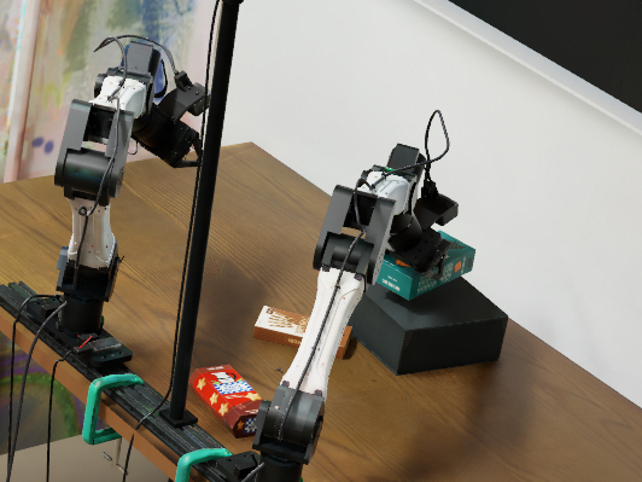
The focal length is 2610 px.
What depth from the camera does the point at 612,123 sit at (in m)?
4.219

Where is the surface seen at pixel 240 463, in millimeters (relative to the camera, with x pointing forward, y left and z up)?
(3715, 114, -316)

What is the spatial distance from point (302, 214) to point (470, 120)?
1.151 ft

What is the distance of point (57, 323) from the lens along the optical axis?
398.0cm

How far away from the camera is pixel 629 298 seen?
424.9cm

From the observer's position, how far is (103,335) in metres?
3.988

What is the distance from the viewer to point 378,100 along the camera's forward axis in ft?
15.318

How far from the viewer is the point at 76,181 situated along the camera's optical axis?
3.720m

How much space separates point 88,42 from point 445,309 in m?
1.007

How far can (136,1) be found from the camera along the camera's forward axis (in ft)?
15.867

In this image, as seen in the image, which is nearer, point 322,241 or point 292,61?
point 322,241

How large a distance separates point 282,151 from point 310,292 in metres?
0.631

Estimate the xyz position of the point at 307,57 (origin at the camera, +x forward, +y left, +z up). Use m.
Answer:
(4.809, 0.026, 0.338)

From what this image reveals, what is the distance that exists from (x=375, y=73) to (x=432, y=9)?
0.194m

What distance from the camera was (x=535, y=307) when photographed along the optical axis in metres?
4.428

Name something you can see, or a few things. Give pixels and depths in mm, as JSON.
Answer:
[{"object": "red cookie box", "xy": [217, 384], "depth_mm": 3917}]

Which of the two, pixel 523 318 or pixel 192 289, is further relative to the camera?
pixel 523 318

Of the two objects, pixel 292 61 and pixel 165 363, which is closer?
pixel 165 363
